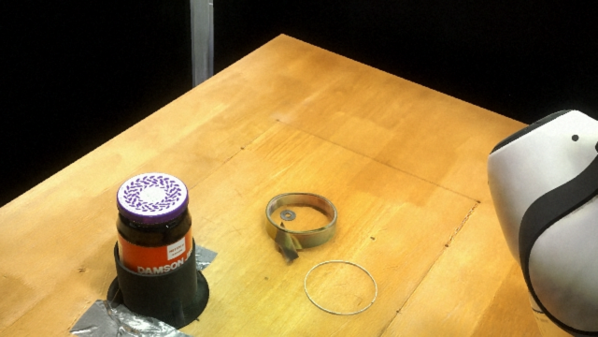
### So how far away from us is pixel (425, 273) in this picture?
32.2 inches

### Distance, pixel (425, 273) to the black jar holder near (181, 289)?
10.9 inches

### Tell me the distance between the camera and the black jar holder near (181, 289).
28.4 inches

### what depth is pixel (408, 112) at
42.8 inches

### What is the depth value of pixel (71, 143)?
50.9 inches

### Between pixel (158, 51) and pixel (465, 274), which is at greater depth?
pixel (158, 51)

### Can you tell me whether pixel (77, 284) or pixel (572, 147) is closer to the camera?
pixel (572, 147)

